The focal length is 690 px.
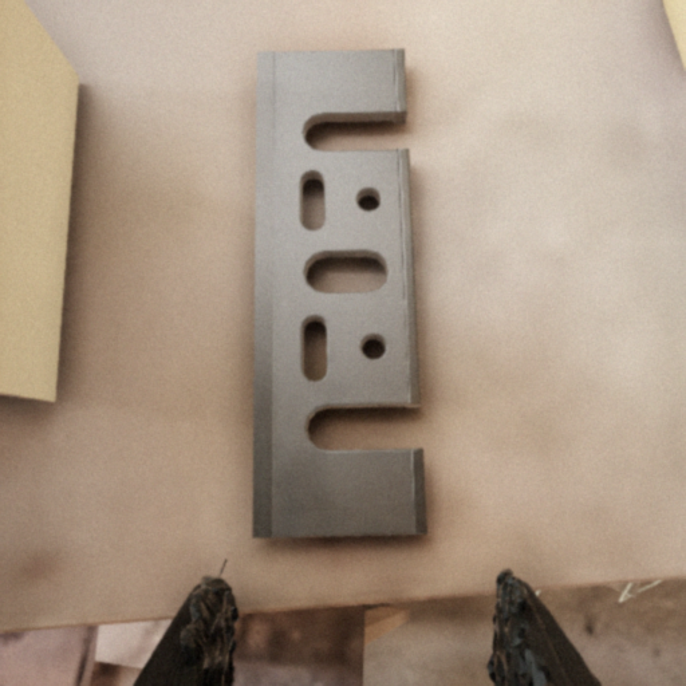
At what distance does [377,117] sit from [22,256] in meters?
0.070

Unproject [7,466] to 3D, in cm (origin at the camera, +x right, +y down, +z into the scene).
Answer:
(-5.9, 2.2, 12.2)

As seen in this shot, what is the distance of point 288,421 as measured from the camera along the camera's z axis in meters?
0.120

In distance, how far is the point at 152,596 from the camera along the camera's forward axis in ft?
0.385

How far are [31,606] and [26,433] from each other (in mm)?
29

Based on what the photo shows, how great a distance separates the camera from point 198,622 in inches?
3.70

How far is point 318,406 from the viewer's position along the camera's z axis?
0.395 feet

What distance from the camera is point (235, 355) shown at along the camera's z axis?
0.417ft

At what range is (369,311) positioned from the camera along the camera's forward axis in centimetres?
12.4

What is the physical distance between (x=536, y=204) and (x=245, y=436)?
71 mm

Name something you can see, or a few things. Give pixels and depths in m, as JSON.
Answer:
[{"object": "slotted metal plate", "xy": [370, 495], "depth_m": 0.117}]

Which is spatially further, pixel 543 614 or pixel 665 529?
pixel 665 529

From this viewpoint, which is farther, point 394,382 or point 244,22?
point 244,22

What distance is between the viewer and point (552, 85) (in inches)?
5.54

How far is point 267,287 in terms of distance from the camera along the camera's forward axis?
12.5 cm

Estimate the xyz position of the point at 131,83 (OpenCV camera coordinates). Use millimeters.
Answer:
(-43, -53, 141)

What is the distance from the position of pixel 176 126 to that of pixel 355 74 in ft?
0.122
